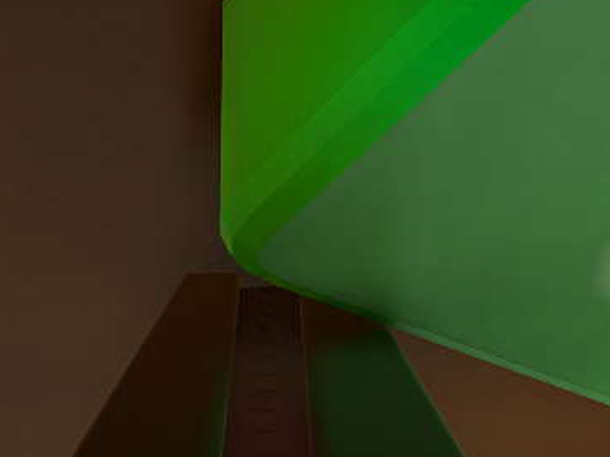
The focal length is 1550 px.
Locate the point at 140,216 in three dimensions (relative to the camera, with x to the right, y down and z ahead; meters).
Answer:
(-0.014, -0.001, 0.130)

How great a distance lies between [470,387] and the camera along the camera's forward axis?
0.509ft

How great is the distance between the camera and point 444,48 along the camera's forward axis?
3.19 inches

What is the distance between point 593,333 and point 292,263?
0.86 inches

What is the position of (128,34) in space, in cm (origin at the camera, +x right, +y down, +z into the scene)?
(-1.3, -1.4, 11.2)

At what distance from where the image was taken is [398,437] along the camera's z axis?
0.08m

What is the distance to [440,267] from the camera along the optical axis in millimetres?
97

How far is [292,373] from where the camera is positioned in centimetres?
9.6

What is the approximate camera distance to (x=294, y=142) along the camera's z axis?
0.09 m

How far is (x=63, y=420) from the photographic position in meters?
0.16

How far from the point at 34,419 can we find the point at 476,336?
0.227 feet

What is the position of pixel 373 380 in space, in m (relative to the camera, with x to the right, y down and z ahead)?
(0.004, 0.009, 0.091)

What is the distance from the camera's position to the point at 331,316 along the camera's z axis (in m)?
0.11

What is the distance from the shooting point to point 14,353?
148mm
